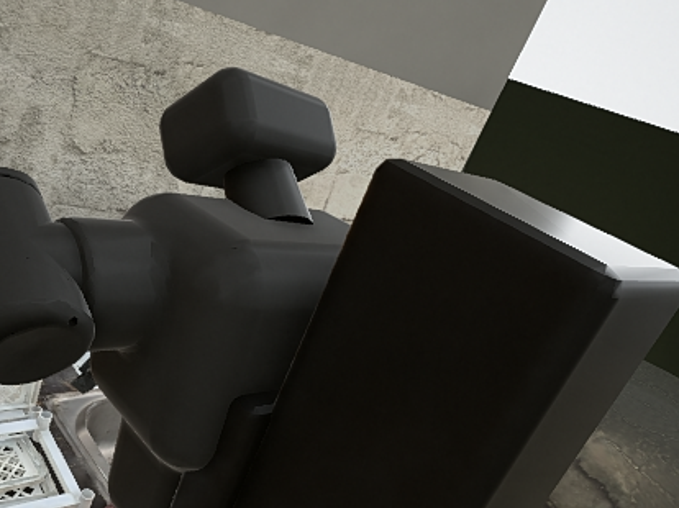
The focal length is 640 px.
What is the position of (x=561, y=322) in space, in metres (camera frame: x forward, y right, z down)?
(0.328, 0.109, 0.034)

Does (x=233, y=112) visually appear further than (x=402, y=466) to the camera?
Yes

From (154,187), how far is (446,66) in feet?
2.861

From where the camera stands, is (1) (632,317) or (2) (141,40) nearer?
(1) (632,317)

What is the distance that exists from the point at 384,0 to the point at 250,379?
1289mm

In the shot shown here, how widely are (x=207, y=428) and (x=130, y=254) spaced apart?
0.457 ft

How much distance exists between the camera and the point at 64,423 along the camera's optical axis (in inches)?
42.25

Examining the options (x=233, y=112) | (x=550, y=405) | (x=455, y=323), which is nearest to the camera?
(x=550, y=405)

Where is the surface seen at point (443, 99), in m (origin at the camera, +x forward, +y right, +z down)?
(1.844, 0.283, -0.426)

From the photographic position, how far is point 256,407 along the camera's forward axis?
454 mm

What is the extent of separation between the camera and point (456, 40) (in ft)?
5.777

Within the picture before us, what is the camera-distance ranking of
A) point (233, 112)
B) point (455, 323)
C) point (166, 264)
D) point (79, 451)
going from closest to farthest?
1. point (455, 323)
2. point (166, 264)
3. point (233, 112)
4. point (79, 451)

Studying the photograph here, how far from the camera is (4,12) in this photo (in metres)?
1.040

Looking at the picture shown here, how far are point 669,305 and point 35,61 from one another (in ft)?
3.558

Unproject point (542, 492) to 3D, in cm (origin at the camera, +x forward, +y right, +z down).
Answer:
(43.9, 13.7, 16.3)

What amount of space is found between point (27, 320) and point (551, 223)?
0.320m

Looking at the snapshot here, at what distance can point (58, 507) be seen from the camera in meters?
0.850

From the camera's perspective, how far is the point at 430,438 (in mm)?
371

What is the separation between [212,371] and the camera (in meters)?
0.442

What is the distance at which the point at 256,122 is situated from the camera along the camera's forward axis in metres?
0.530

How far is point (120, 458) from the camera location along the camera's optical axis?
1.847ft

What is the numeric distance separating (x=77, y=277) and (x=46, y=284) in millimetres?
33

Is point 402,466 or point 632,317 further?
point 402,466
